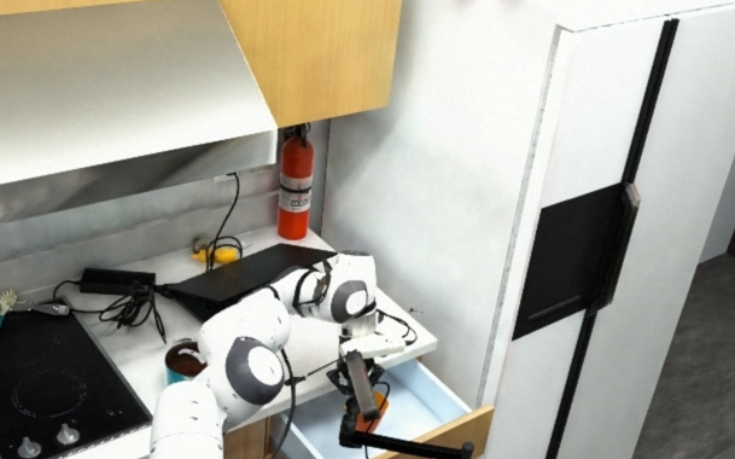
distance from camera to the spot at pixel 454,204? -> 2.19 m.
distance from camera to the freezer door @ 591,64? -> 1.85 m.
distance from camera to the refrigerator door @ 692,69? -> 2.09 m.
distance from camera to the fire extinguisher @ 291,204? -> 2.50 m.
